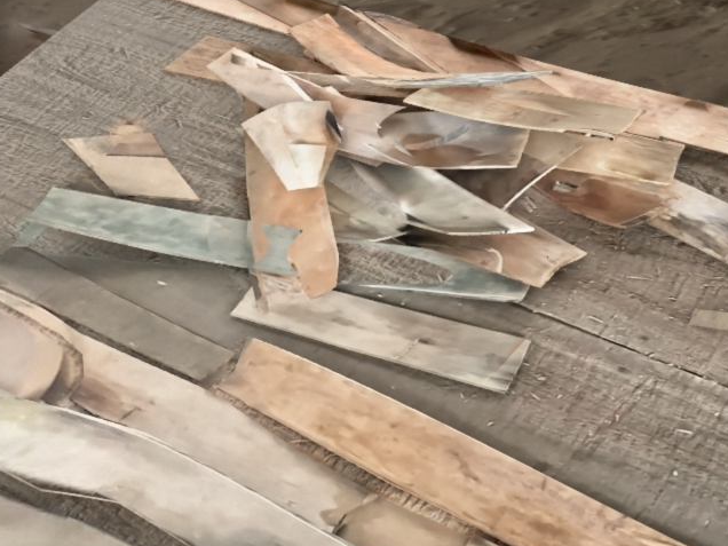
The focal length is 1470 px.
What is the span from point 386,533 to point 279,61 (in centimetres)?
79.6

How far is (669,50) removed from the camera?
335.3cm

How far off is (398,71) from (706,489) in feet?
2.396

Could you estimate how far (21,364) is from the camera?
1.618m

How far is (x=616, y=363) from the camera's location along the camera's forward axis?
59.24 inches

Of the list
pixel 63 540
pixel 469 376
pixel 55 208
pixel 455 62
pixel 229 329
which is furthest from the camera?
pixel 455 62

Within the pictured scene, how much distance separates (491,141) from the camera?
1698 mm

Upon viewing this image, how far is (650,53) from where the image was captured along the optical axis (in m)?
3.356

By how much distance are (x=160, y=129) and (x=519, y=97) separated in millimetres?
472

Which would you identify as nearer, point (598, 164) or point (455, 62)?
point (598, 164)

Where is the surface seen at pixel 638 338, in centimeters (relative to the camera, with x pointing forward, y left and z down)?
(152.5, -28.0, 6.7)

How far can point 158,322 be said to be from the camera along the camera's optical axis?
1.632m

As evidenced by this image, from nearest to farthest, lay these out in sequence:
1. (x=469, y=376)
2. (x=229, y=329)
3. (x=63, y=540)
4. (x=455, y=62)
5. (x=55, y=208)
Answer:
(x=63, y=540), (x=469, y=376), (x=229, y=329), (x=55, y=208), (x=455, y=62)

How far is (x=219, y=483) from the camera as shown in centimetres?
141.6

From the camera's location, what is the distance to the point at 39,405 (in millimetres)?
1542

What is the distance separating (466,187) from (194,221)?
1.058ft

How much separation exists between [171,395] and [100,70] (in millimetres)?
640

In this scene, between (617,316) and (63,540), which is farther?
(617,316)

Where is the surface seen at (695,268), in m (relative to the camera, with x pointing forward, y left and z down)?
(1.589, -0.352, -0.005)

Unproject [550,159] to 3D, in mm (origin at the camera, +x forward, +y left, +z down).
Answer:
(1696, -212, -129)

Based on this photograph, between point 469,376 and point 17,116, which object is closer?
point 469,376

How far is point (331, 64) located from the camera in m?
1.900

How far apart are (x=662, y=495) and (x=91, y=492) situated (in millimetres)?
546
